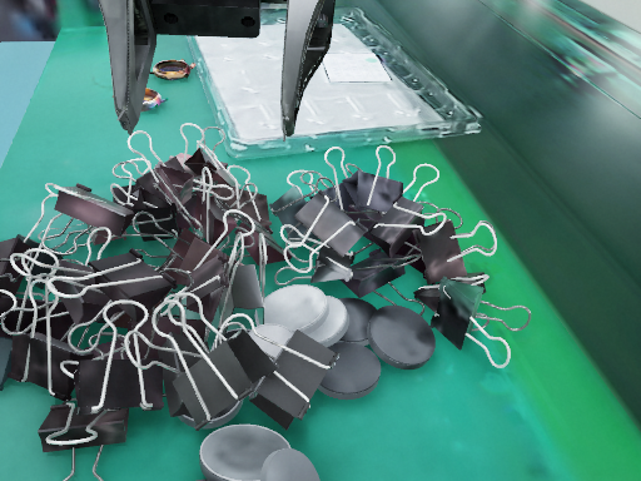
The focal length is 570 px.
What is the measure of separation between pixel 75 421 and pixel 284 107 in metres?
0.187

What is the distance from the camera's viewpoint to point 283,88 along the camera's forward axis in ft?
0.735

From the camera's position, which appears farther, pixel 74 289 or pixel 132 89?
pixel 74 289

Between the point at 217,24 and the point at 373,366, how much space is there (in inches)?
7.96

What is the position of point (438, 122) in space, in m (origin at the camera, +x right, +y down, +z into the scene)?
(0.118, -0.118, 0.573)

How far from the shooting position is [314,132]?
0.542 metres

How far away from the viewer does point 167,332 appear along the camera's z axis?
324 mm

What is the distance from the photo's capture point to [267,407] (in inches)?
11.89

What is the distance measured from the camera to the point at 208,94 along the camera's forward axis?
61.7 cm

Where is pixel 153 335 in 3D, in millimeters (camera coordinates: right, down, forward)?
(-93, 53, 320)

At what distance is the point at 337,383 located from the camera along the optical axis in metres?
0.322

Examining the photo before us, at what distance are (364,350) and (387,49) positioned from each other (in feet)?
1.710

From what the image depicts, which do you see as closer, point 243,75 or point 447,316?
point 447,316

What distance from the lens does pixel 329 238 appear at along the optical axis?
0.374 metres

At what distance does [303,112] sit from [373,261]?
0.228m

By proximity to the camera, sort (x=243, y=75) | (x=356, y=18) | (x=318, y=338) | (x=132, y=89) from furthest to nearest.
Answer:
1. (x=356, y=18)
2. (x=243, y=75)
3. (x=318, y=338)
4. (x=132, y=89)

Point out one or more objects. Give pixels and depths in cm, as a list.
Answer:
- disc [391,326]: 35.1 cm
- black binder clip [233,367]: 26.6 cm

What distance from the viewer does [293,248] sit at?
0.416 m
